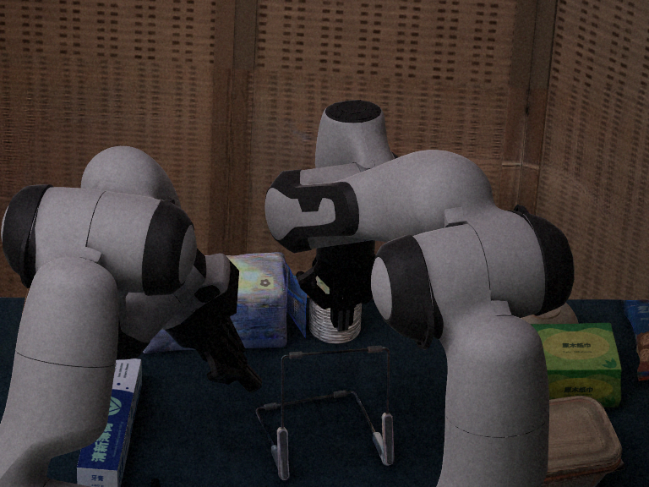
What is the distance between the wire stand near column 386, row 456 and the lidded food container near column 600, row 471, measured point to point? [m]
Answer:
approx 0.29 m
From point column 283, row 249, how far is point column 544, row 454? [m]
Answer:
Straight line: 1.74 m.
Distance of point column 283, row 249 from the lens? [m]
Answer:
Looks like 4.24 m.
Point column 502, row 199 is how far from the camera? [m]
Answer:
It's roughly 4.12 m from the lens.
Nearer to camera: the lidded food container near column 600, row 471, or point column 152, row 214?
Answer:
Should be point column 152, row 214.
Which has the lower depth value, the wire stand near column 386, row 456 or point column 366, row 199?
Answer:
Closer: point column 366, row 199
